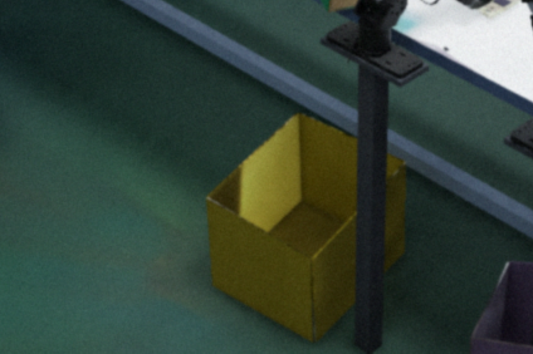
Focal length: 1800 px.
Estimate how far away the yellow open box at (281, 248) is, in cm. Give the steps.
True span ≈ 46.4 cm
Edge pixels: (281, 125), (281, 325)
Apparent span = 325 − 125 = 200 px
Depth = focal length × true span ÷ apparent span = 1800 × 46.4 ÷ 200 = 417.6 cm
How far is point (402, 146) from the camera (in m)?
4.135
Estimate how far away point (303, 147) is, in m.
4.187
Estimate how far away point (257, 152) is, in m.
4.027
